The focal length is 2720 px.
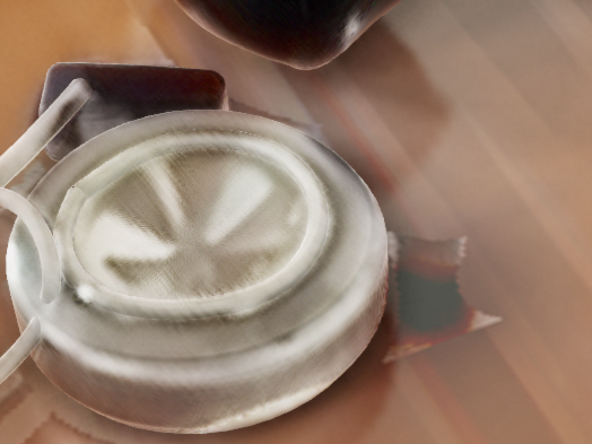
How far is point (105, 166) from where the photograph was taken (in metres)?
0.477

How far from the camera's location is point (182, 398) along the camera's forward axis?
1.470 ft

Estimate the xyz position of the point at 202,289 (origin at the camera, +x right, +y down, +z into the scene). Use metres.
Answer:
(-0.016, 0.011, 0.456)

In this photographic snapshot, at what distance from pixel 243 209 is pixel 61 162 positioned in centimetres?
3.6

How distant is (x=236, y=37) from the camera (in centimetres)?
51.4

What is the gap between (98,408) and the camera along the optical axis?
0.456 meters

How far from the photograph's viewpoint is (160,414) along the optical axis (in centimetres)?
45.1

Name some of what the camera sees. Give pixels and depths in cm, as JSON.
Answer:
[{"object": "round silver disc", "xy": [147, 315], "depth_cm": 45.1}]

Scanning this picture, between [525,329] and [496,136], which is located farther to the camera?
[496,136]

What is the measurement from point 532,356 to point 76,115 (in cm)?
9.8

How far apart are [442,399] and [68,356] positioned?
0.208 feet

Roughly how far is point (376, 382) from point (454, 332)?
0.058ft

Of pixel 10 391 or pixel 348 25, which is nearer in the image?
pixel 10 391

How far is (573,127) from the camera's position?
0.508 meters

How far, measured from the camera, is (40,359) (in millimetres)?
462

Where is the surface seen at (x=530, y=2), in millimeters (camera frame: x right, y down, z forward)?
(46, -43, 536)

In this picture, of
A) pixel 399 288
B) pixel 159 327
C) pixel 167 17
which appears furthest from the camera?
pixel 167 17

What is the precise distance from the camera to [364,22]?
1.680 feet
